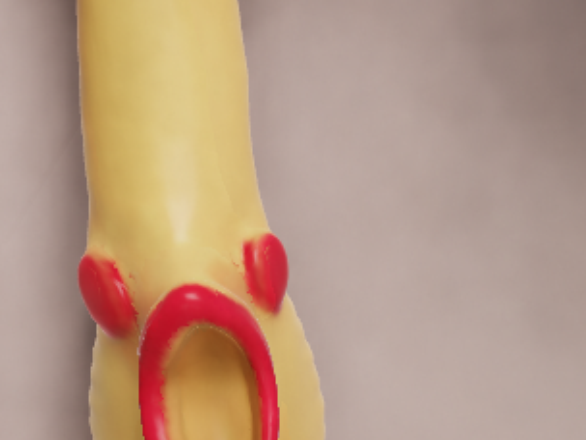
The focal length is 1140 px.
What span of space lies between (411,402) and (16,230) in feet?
0.270

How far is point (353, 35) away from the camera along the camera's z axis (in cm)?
21.2

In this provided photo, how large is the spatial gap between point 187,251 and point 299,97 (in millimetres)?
60

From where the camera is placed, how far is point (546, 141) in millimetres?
225

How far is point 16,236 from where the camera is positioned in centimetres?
19.7

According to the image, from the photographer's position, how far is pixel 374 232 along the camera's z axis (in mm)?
216

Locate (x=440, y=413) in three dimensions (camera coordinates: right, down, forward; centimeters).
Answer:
(2.9, 3.8, 22.4)

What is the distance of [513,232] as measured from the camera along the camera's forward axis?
22.5 cm

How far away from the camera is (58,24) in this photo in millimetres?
196

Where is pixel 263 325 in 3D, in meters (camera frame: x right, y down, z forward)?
(-0.004, 0.015, 0.165)

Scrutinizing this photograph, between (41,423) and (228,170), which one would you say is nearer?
(228,170)

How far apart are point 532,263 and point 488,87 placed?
0.118 feet

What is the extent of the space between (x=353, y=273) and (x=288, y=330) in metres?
0.047

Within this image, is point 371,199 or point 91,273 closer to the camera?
point 91,273

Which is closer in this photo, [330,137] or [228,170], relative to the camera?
[228,170]

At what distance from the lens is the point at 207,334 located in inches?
6.15

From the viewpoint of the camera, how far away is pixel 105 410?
0.174m
